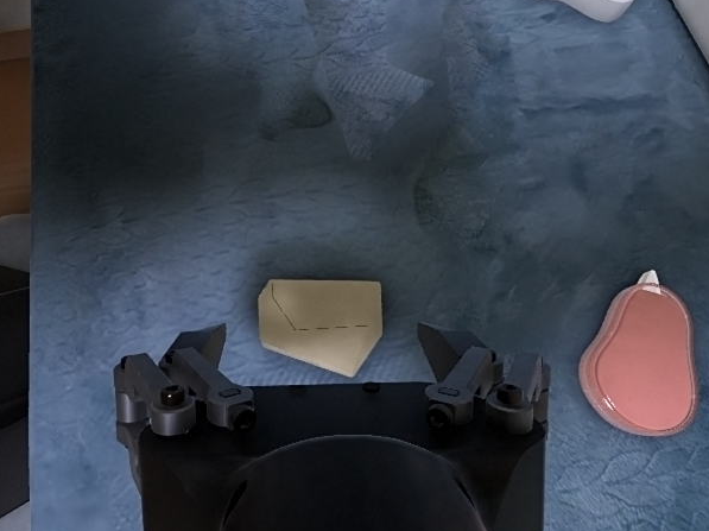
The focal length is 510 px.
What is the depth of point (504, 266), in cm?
28.3
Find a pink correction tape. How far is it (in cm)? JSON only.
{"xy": [649, 392], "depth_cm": 24.5}
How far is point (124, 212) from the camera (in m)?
0.30
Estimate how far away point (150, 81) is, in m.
0.33
